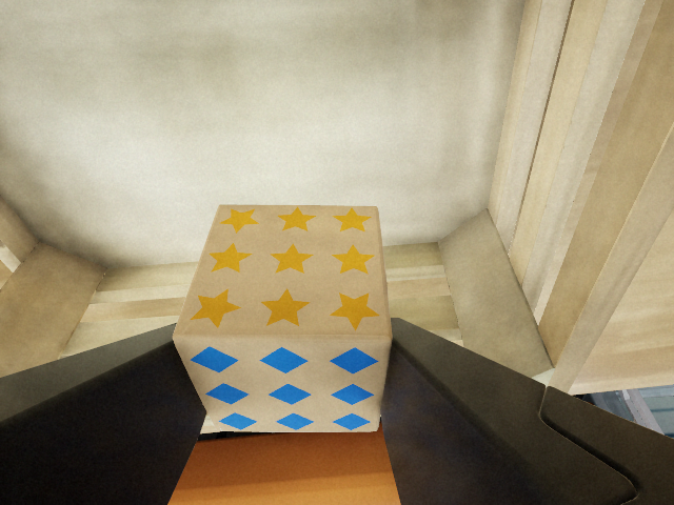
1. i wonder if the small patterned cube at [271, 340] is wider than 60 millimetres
no
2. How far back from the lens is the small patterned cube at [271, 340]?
about 53 millimetres
